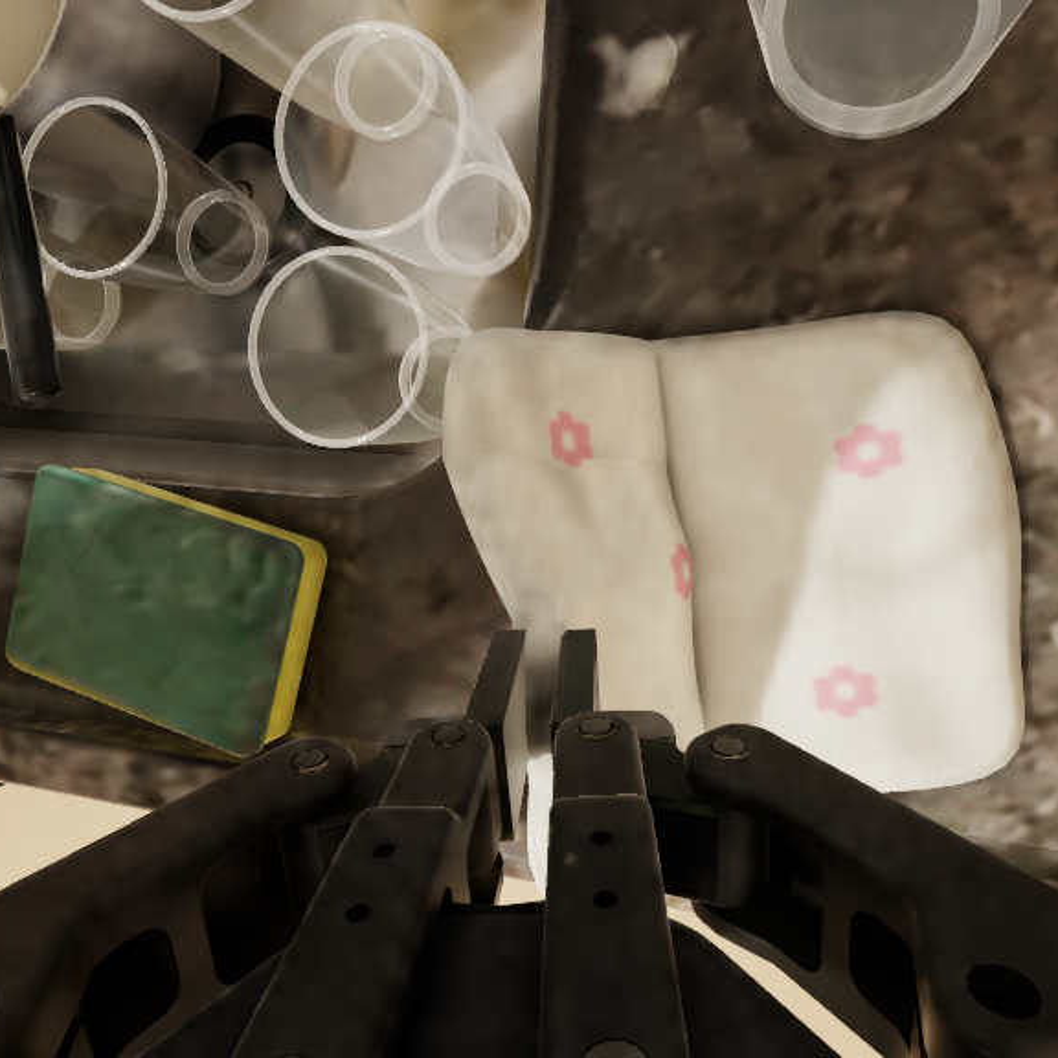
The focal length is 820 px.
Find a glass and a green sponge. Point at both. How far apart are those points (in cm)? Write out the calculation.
Glass: pixel (322, 322), depth ≈ 37.7 cm
Green sponge: pixel (89, 616), depth ≈ 29.6 cm
Gap across the image ≈ 13.9 cm
Depth gap = 37.7 − 29.6 = 8.1 cm
Distance = √(gap across the image² + depth gap²) = √(13.9² + 8.1²) = 16.1 cm
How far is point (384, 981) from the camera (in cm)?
7.2
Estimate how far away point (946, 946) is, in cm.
7.7
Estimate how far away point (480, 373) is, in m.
0.192
